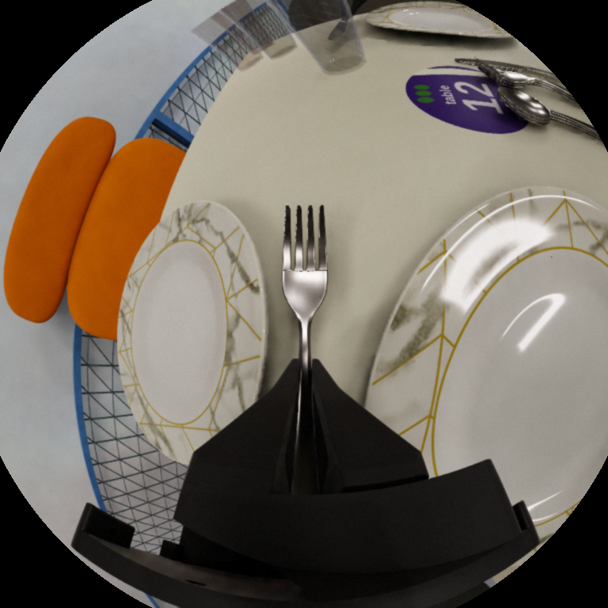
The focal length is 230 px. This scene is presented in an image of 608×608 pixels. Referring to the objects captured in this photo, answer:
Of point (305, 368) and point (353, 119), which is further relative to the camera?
point (353, 119)

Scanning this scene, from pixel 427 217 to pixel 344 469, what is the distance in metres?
0.143

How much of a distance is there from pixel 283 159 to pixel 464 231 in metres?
0.168

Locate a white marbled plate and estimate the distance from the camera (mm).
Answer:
[192,279], 197 mm

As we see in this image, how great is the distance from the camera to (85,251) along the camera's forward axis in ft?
1.460

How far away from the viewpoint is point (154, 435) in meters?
0.182

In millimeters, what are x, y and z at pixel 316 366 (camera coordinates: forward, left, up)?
(99, -5, -27)

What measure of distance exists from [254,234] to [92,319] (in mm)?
618

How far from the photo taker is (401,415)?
102mm

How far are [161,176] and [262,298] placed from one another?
737mm

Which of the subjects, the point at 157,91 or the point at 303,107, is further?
the point at 157,91

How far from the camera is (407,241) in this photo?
0.132 meters

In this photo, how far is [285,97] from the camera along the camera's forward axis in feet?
0.690

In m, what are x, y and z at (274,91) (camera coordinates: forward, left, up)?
(0.225, 0.041, 0.290)

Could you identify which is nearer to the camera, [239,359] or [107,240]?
[239,359]

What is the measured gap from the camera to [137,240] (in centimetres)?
56.5

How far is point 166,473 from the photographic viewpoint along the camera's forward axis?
0.894 m

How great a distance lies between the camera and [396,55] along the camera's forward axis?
15.1 cm
